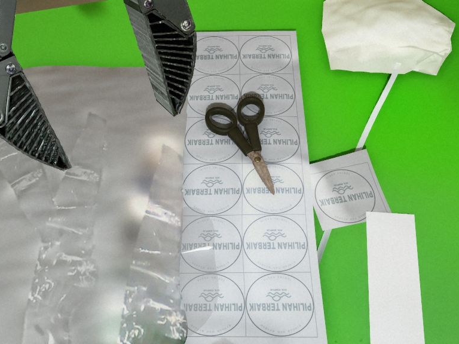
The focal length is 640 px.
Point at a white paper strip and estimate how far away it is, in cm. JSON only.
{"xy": [401, 316], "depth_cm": 44.7}
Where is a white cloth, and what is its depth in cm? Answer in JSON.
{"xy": [368, 45], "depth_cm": 56.3}
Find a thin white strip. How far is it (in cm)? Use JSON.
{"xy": [392, 80], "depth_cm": 55.3}
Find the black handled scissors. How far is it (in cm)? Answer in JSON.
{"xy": [253, 153], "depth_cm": 52.0}
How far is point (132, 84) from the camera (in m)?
0.569
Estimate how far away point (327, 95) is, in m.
0.557
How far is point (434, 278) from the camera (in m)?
0.462
